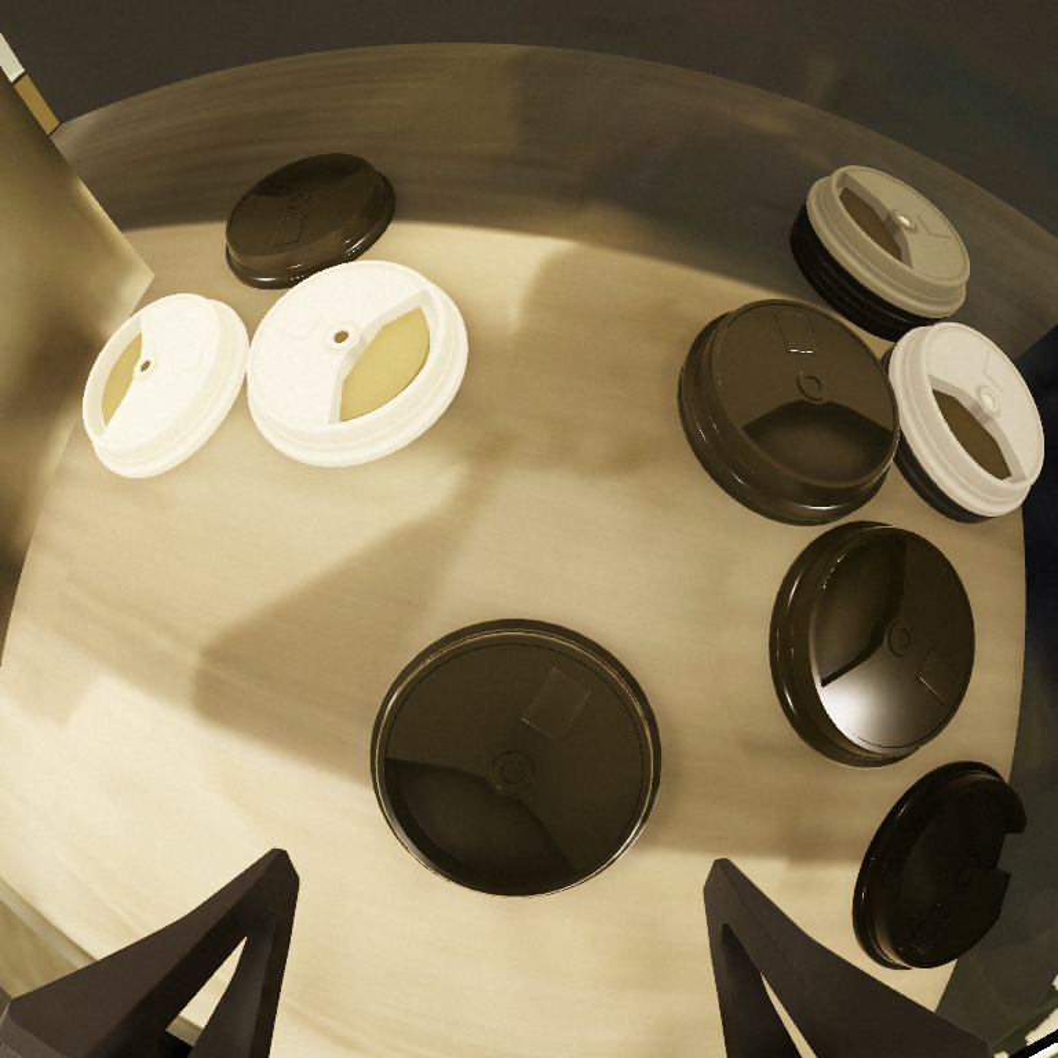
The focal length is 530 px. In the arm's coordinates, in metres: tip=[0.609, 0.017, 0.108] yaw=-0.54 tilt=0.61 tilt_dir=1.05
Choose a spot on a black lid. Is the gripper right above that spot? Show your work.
Black lid: pixel (882, 645)
Spot straight below the gripper: (506, 828)
Offset right in the picture ≈ 0.127 m
Offset up in the picture ≈ 0.053 m
Picture right, in the arm's axes = (cos(yaw), sin(yaw)) = (cos(-0.54), sin(-0.54)) = (0.858, -0.514)
Picture up, in the arm's axes = (-sin(yaw), cos(yaw)) = (0.514, 0.858)
Move = offset right * picture right + offset up * picture up = 0.127 * (0.858, -0.514) + 0.053 * (0.514, 0.858) = (0.136, -0.020) m
Goal = tip + move = (0.609, 0.017) + (0.136, -0.020) = (0.745, -0.003) m
Length of the move = sqrt(0.136^2 + (-0.020)^2) = 0.137 m
Lined up (within 0.02 m)? 0.137 >= 0.02, so no
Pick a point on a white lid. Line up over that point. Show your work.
White lid: pixel (339, 346)
Spot straight below the gripper: (506, 828)
Offset right in the picture ≈ -0.064 m
Offset up in the picture ≈ 0.163 m
Picture right, in the arm's axes = (cos(yaw), sin(yaw)) = (cos(-0.54), sin(-0.54)) = (0.858, -0.514)
Picture up, in the arm's axes = (-sin(yaw), cos(yaw)) = (0.514, 0.858)
Move = offset right * picture right + offset up * picture up = -0.064 * (0.858, -0.514) + 0.163 * (0.514, 0.858) = (0.029, 0.173) m
Goal = tip + move = (0.609, 0.017) + (0.029, 0.173) = (0.638, 0.190) m
Length of the move = sqrt(0.029^2 + 0.173^2) = 0.175 m
Lined up before the move (within 0.02 m)? 0.175 >= 0.02, so no
